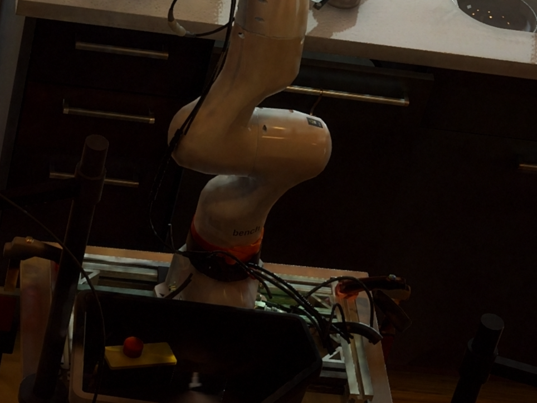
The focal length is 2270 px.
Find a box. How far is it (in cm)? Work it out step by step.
Pixel: (150, 364)
Opposite edges: (136, 337), (140, 386)
Size in pixels = √((140 − 136)² + (386 − 337)²) = 49 px
Physical size ≈ 7.6 cm
Distance = focal length × physical size / size in pixels = 2270 × 7.6 / 49 = 352.1 cm
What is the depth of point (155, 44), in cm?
415.7
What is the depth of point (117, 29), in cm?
413.3
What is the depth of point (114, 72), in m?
4.194
